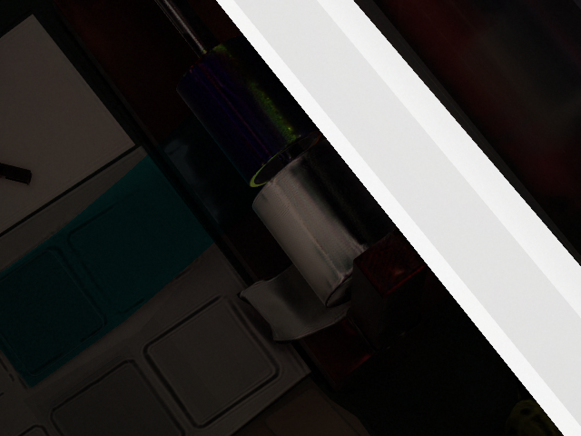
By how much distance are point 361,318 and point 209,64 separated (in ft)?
1.049

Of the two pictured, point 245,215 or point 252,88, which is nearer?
point 252,88

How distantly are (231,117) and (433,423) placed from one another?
0.434m

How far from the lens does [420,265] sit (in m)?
2.120

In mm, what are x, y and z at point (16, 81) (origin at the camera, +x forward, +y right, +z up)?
(2531, -325, 162)

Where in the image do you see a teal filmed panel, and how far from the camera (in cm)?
(46,330), 244.4 cm

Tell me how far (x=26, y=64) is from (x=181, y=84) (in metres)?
0.300

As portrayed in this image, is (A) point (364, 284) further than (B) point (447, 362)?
No

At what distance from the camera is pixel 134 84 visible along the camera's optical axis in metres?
2.475

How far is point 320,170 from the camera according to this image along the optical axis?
7.347 feet

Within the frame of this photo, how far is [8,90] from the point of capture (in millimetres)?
2528

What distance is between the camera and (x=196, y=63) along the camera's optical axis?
229.1 centimetres

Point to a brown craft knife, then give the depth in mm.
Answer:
(11, 170), 2496 mm

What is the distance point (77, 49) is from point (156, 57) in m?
0.117

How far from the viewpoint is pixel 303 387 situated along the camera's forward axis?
2432 mm

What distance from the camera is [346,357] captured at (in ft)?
7.842

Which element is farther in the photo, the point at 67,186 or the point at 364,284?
the point at 67,186

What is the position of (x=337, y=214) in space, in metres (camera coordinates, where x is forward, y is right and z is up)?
(2.227, 0.049, 0.003)

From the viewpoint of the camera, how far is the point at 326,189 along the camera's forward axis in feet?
7.328

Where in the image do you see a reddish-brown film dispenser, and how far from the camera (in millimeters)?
[157, 222], 2438 millimeters
